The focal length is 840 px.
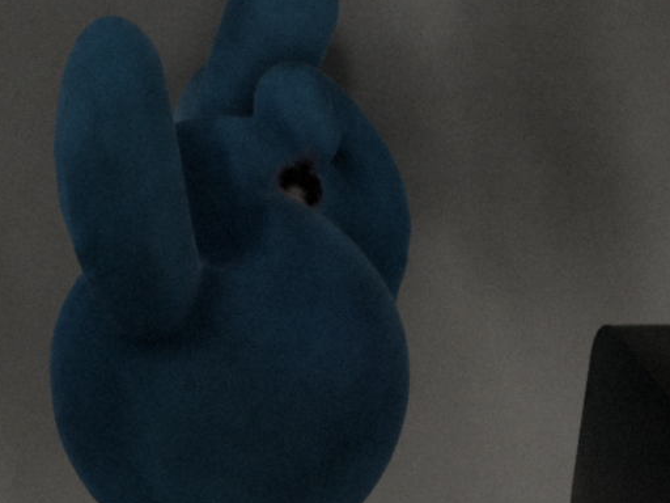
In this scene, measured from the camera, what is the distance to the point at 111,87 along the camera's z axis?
0.06 m

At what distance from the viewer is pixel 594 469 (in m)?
0.07

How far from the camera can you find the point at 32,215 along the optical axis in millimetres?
156

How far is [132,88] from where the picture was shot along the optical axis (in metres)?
0.06

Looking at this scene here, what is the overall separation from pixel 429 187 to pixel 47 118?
71 mm

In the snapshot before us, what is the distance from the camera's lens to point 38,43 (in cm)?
14.5

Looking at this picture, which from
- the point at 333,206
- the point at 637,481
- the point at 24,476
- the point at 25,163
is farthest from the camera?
the point at 24,476

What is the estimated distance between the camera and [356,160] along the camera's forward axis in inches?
3.81

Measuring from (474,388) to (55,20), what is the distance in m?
0.11

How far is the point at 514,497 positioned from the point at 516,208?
0.216 ft

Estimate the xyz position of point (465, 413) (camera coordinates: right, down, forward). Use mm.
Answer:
(27, 34, 174)

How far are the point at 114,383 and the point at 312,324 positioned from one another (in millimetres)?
18

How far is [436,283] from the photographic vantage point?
6.42 inches

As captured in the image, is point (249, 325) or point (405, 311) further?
point (405, 311)

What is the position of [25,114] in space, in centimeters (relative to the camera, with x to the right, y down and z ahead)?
(-5.6, -2.5, 14.9)

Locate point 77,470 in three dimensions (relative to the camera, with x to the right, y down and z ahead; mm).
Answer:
(-25, 21, 79)

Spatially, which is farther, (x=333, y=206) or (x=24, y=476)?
(x=24, y=476)

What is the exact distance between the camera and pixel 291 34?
10.6 cm

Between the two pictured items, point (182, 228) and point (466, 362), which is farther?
point (466, 362)

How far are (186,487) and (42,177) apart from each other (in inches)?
3.78

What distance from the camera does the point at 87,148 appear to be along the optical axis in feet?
0.20

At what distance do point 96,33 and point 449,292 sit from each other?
0.353 ft

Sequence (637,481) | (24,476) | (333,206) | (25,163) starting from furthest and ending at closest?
(24,476) → (25,163) → (333,206) → (637,481)
